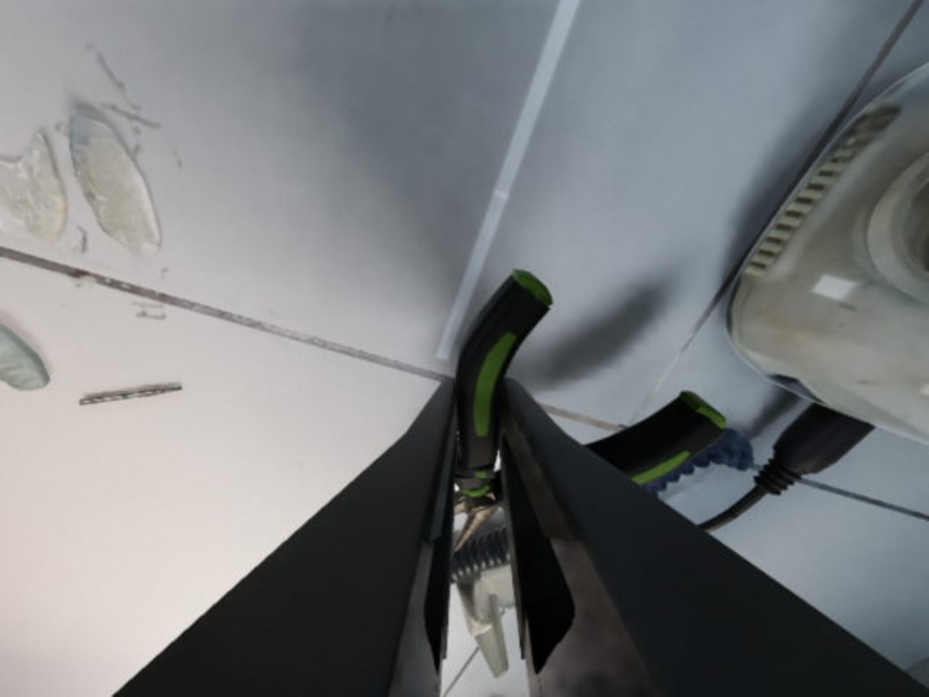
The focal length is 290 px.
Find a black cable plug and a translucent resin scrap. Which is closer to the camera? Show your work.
Black cable plug: pixel (797, 453), depth ≈ 11.9 cm
Translucent resin scrap: pixel (99, 153), depth ≈ 8.4 cm
Comparison: 8.4 < 11.9
Closer: translucent resin scrap
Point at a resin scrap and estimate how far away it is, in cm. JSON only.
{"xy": [42, 204], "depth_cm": 9.0}
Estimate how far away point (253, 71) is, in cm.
8.2
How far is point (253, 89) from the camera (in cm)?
8.4
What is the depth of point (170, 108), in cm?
8.4
